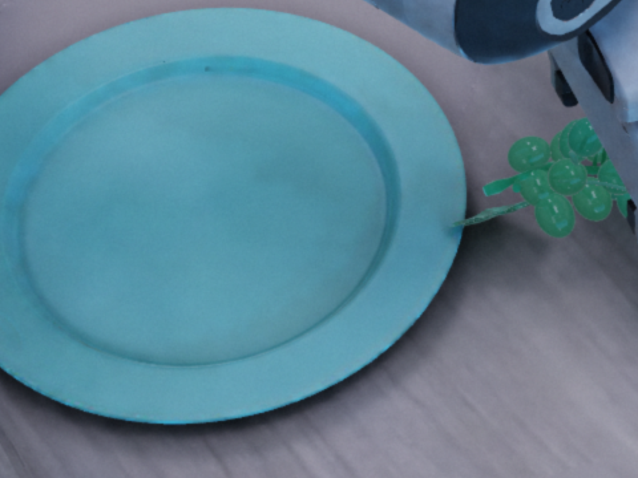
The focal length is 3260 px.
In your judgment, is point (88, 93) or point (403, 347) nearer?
point (403, 347)

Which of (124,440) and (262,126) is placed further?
(262,126)

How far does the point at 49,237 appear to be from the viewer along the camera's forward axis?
1.517 m

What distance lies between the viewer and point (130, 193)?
1.527m

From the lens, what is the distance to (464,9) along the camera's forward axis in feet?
4.030

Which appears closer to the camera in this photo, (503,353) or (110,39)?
(503,353)

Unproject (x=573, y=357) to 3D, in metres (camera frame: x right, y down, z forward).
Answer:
(0.113, 0.053, 1.452)

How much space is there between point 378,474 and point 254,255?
13.3 cm

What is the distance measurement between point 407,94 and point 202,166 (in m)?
0.102

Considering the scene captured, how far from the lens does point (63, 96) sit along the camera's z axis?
1.562m

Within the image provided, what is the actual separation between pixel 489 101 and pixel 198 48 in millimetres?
143

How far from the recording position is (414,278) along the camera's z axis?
1.471 m

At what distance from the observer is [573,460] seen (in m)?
1.418

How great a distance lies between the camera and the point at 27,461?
4.744ft

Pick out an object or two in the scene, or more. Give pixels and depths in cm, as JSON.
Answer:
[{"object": "green grapes", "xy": [544, 183], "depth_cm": 146.7}, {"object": "turquoise plate", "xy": [130, 199], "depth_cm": 152.5}]

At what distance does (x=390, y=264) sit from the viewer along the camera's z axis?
4.850 ft

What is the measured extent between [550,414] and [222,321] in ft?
0.513

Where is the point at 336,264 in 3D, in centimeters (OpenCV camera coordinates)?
(0.8, 1.2, 149.0)
